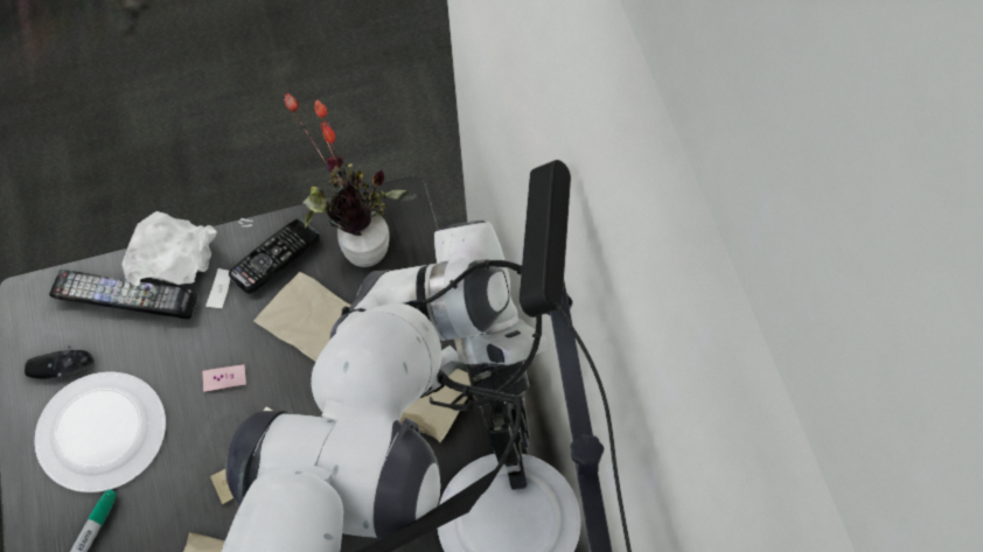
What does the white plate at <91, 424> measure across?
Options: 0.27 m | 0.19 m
0.19 m
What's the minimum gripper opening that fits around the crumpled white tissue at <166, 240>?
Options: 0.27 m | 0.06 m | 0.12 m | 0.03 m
0.12 m
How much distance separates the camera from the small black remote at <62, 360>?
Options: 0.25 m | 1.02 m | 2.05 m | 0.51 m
2.05 m
